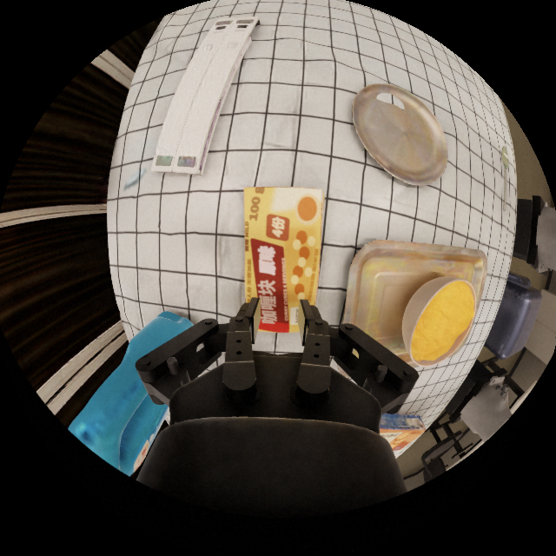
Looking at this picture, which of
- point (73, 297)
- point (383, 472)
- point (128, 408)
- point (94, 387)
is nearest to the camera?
point (383, 472)

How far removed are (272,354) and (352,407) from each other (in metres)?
0.046

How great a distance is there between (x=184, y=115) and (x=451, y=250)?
0.350 metres

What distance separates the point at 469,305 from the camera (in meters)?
0.162

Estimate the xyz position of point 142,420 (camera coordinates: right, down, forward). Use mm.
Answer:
(-123, 128, 115)

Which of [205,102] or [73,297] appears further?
[73,297]

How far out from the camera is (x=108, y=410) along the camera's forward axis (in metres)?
0.075

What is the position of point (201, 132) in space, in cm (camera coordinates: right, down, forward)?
(-7.7, -14.7, 15.1)

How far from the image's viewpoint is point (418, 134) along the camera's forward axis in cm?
15.1

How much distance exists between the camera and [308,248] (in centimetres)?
17.8

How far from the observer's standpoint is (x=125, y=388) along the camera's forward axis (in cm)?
9.6

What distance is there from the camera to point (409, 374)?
0.219 feet

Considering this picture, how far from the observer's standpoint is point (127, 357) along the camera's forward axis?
0.124 m

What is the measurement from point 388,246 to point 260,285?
13.9 cm

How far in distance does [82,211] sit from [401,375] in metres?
0.968

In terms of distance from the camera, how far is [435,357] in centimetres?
18.4

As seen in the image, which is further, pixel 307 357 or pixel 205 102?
pixel 205 102
